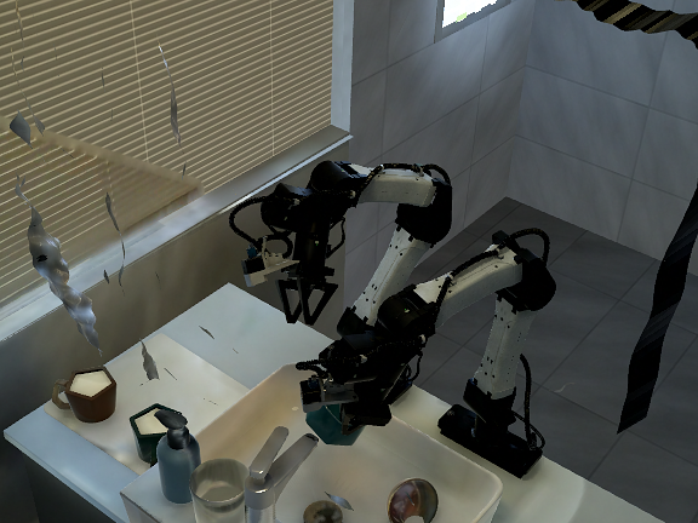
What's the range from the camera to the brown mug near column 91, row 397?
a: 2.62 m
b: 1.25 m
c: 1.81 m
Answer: c: 1.81 m
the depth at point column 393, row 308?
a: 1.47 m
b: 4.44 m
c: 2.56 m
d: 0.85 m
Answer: a: 1.47 m
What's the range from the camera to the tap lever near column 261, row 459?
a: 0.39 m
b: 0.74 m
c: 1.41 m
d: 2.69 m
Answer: c: 1.41 m
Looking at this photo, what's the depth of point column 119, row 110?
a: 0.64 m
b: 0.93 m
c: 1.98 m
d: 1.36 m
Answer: c: 1.98 m
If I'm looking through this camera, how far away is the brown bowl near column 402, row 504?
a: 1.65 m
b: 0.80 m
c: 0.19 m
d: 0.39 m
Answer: a: 1.65 m
